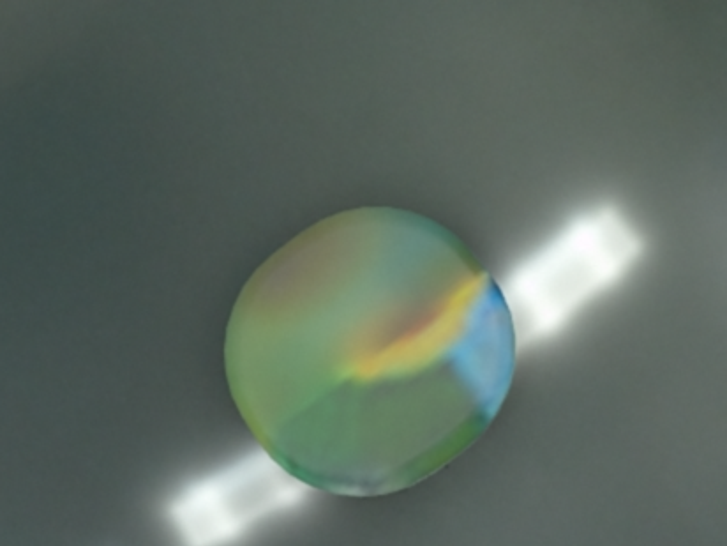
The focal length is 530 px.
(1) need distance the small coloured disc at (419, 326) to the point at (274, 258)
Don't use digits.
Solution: Three centimetres
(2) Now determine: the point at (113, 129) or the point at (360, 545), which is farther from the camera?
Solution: The point at (113, 129)
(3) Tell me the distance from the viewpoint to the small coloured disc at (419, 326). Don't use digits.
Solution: Eight centimetres
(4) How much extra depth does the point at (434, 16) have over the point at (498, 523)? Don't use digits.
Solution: Three centimetres
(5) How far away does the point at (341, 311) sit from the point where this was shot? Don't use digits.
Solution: Nine centimetres
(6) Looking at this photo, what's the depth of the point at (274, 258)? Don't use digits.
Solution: Nine centimetres
